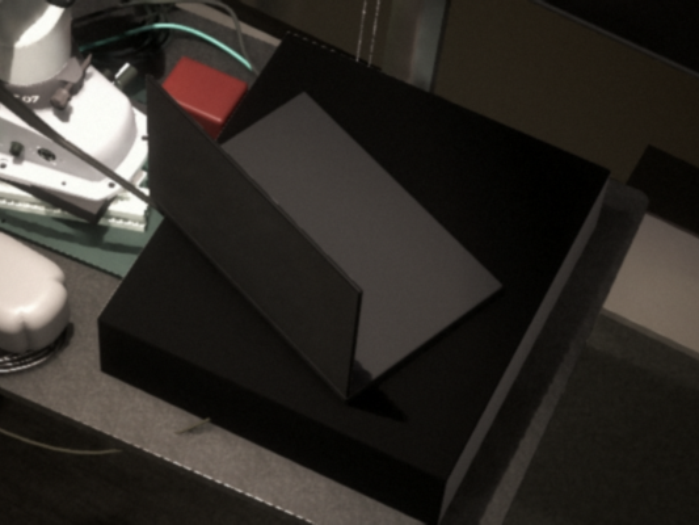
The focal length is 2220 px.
Query: How far is the white case near <9, 313> to the laptop near <293, 175>?
Result: 1.2 feet
Query: Are the camera and the laptop near <293, 175> separated by more than 15 feet? Yes or no?
Result: No
Query: Work out how far point <5, 353> is from the camera's viewpoint.
Result: 8.6 feet
Query: Work out how far the white case near <9, 313> is from the camera's viewpoint.
Result: 8.3 feet
